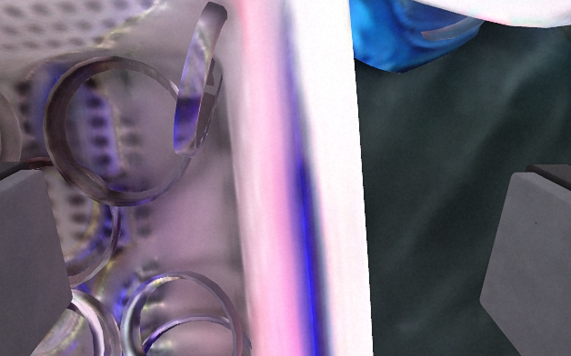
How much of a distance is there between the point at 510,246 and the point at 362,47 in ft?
0.463

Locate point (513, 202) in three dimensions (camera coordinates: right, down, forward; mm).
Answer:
(37, 4, 62)

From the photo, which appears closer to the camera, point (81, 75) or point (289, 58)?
point (289, 58)

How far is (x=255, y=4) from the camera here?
11.4 cm

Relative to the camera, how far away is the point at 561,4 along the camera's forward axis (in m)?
0.142

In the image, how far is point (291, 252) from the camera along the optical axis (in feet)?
0.367

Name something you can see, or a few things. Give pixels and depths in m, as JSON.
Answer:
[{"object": "ring", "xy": [205, 33], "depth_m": 0.131}]

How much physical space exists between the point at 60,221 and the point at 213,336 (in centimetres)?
10.8

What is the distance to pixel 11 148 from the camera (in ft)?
0.557

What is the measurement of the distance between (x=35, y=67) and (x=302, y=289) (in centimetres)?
17.4

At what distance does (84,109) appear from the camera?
0.189 metres

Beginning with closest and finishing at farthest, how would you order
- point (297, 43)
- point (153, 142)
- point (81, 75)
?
point (297, 43)
point (81, 75)
point (153, 142)

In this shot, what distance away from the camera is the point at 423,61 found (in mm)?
195

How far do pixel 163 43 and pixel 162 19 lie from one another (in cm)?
2.0

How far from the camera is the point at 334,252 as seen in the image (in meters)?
0.104

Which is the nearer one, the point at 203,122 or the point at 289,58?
the point at 289,58

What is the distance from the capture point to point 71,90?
17.5 centimetres

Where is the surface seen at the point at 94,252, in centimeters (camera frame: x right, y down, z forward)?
(-10.7, 4.1, 20.0)
